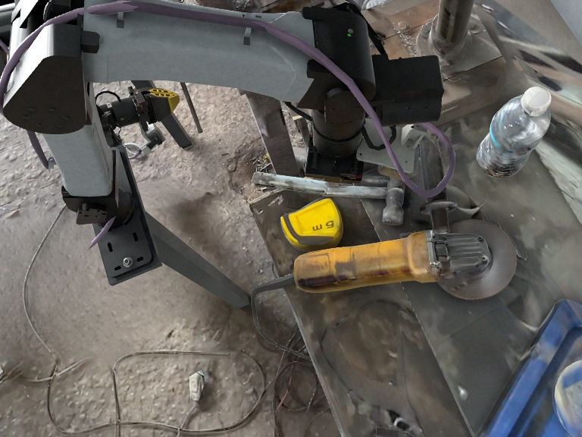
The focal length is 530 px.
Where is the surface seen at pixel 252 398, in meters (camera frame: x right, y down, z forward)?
(-0.118, 0.556, 1.634)

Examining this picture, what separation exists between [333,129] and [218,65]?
159 mm

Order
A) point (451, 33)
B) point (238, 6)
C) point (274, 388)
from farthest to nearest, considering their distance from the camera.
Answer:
point (274, 388) → point (238, 6) → point (451, 33)

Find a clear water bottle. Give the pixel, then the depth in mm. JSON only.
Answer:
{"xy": [498, 157], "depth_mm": 711}

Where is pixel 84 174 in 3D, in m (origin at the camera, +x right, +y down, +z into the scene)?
(-0.238, -0.050, 0.609)

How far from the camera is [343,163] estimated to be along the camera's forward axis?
0.62 metres

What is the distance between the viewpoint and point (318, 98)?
46.7 centimetres

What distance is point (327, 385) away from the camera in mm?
766

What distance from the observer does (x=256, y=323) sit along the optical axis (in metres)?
0.92

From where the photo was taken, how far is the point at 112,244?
0.78 metres

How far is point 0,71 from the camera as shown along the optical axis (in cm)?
83.5

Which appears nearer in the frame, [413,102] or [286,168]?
[413,102]

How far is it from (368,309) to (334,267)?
0.357ft

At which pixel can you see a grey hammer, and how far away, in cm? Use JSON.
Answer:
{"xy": [283, 183], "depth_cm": 80.0}

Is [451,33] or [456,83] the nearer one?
[451,33]

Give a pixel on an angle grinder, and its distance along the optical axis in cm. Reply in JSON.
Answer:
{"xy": [470, 273], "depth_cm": 68.9}

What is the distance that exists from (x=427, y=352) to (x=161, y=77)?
0.54 m

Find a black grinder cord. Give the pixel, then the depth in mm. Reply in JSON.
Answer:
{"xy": [264, 286], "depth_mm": 814}

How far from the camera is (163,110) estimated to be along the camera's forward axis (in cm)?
115.4

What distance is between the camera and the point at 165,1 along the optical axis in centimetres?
40.8
